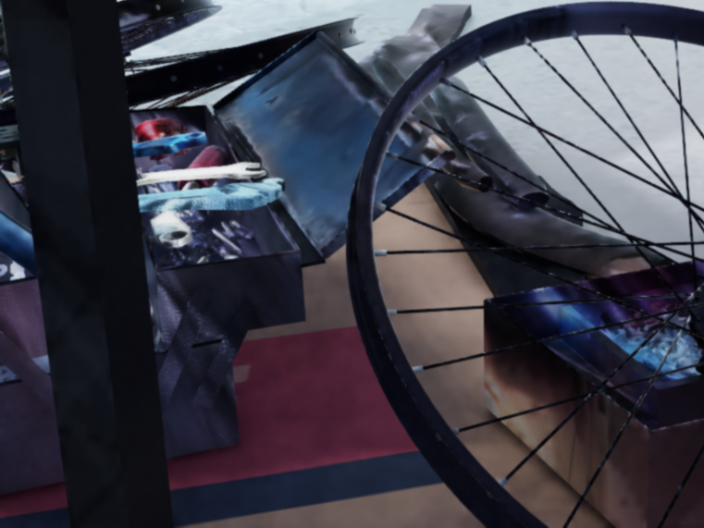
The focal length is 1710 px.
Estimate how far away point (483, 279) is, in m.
1.451
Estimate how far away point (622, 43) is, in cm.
214.3
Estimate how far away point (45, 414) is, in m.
1.135
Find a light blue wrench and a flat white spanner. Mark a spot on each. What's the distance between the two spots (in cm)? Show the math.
Light blue wrench: at (262, 197), depth ≈ 124.1 cm
Flat white spanner: at (194, 173), depth ≈ 130.3 cm
Offset in the image plane ≈ 6.2 cm
Depth offset = 130.3 - 124.1 = 6.2 cm
Straight-line distance = √(offset in the image plane² + depth offset²) = √(6.2² + 6.2²) = 8.8 cm
